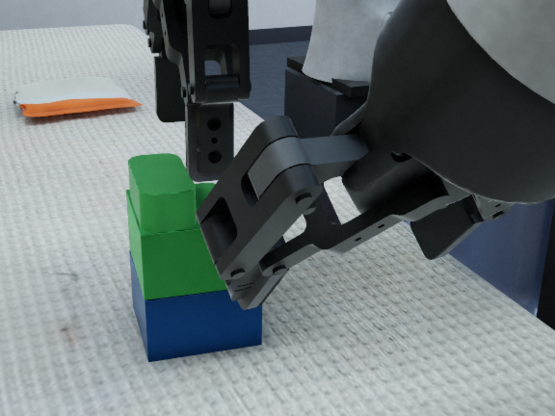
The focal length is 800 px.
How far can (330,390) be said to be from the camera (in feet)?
1.330

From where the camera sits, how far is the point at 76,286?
50.1 centimetres

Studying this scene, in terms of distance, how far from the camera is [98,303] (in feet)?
1.582

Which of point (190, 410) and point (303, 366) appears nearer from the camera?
point (190, 410)

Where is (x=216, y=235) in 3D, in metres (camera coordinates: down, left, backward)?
(0.009, 0.020, -0.261)

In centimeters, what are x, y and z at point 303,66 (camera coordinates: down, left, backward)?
(-18.0, -3.3, -102.3)

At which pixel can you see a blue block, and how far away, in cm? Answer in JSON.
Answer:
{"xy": [168, 339], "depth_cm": 42.4}

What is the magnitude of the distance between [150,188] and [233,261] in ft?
0.519

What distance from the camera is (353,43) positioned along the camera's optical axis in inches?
37.33

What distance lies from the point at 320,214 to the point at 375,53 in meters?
0.058

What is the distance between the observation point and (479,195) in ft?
0.732

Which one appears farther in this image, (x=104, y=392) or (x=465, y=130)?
(x=104, y=392)

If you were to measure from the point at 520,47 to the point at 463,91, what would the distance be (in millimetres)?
26

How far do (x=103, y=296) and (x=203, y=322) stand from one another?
9.3cm

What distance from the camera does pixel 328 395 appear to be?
0.402 meters

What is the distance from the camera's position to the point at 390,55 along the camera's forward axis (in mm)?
222

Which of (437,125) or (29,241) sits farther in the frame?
(29,241)

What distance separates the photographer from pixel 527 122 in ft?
0.643
